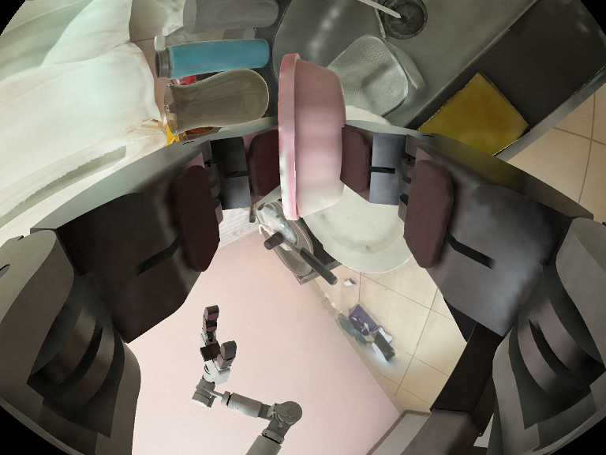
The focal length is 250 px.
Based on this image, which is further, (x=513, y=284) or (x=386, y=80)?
(x=386, y=80)

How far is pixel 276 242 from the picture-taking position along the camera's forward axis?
21.19 inches

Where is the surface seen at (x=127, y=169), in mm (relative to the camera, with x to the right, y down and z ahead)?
(-54, -18, 62)

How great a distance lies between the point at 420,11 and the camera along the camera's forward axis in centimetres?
26.4

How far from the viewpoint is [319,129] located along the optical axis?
113mm

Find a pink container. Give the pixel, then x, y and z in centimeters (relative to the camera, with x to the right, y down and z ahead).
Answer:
[321,171], at (0.9, -2.9, 12.4)

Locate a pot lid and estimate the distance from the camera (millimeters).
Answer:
(269, 219), 553 millimeters

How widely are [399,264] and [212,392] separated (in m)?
0.855

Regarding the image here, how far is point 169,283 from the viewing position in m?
0.057

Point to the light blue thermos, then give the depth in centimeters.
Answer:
(210, 58), 33.4 centimeters

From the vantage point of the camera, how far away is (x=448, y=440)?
0.341 meters

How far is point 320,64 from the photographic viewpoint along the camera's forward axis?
43.9 cm

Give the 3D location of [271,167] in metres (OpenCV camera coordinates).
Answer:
(-0.015, -0.030, 0.118)

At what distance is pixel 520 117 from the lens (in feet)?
0.509

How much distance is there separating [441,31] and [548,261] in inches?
15.79

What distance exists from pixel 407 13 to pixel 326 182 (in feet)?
1.334

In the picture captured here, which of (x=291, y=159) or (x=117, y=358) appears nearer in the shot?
(x=117, y=358)

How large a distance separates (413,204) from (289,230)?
1.489 feet

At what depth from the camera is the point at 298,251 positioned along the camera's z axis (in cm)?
53.1

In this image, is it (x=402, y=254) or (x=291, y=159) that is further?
(x=402, y=254)
